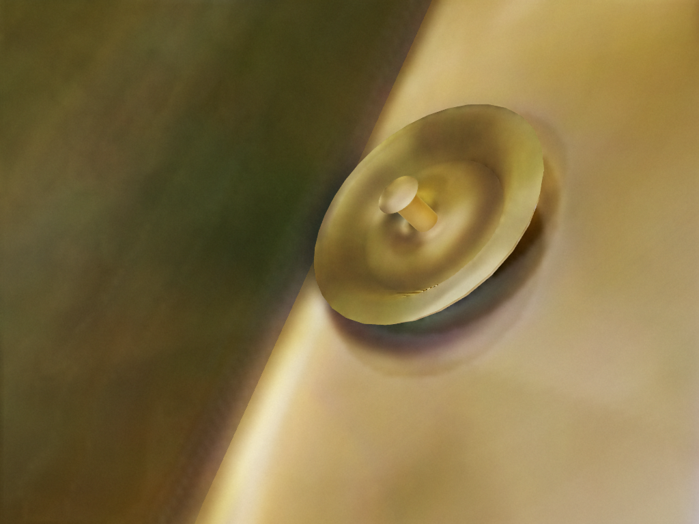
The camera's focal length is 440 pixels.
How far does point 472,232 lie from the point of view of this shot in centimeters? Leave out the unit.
12.5

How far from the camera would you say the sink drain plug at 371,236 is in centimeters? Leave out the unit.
15.3

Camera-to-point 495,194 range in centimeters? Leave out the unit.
12.7

